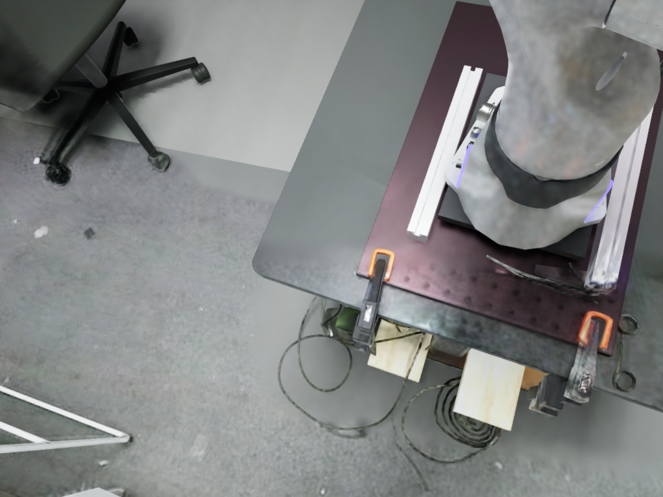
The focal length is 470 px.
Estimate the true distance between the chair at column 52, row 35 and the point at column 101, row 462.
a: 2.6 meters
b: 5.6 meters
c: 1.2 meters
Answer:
c
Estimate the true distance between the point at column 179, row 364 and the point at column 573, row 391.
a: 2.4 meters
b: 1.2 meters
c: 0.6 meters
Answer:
b
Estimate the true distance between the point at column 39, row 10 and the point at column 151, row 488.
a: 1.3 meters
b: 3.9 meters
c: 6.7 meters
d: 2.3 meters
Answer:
a
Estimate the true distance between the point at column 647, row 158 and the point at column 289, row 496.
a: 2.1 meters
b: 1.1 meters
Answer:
b
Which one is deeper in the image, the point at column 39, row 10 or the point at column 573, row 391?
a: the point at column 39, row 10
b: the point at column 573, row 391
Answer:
a
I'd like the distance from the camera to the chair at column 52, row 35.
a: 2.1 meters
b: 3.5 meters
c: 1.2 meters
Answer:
c
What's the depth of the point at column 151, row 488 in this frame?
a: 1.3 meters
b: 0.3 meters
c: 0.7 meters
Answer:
a
